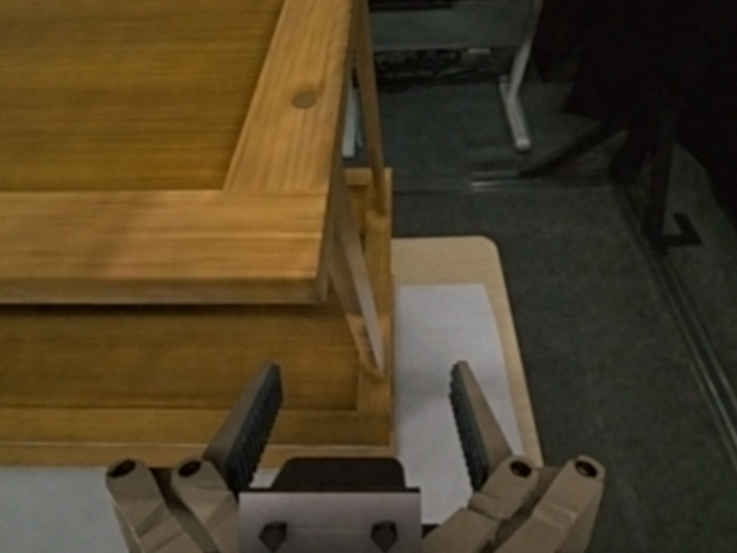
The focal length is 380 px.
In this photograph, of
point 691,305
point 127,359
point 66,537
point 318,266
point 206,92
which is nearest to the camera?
point 318,266

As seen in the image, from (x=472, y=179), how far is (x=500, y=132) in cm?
34.9

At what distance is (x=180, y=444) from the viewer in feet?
0.74

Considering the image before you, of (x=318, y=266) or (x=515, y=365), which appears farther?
(x=515, y=365)

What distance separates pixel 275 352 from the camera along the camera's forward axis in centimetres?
25.3

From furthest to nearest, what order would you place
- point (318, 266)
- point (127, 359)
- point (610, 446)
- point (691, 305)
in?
point (691, 305) > point (610, 446) > point (127, 359) > point (318, 266)

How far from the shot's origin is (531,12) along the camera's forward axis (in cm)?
134.8

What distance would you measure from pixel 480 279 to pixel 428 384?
16.9 centimetres

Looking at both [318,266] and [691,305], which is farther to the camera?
[691,305]

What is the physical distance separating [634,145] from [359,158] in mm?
967

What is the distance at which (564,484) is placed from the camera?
10.1 centimetres

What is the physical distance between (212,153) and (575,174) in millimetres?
1632

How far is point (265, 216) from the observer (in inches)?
2.67

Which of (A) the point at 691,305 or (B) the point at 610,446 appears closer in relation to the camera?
(B) the point at 610,446

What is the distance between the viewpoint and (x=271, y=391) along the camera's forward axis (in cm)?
15.6

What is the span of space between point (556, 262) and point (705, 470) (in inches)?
25.68

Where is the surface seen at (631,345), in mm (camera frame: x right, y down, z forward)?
(758, 201, 1069)

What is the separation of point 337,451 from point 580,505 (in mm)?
324

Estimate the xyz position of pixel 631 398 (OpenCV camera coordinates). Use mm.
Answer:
(707, 327, 994)

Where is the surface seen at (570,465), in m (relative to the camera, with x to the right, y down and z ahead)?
(0.057, 0.054, 0.106)

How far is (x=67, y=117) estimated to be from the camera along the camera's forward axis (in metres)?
0.09

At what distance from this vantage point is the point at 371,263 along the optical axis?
0.928ft

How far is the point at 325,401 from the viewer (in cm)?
23.4
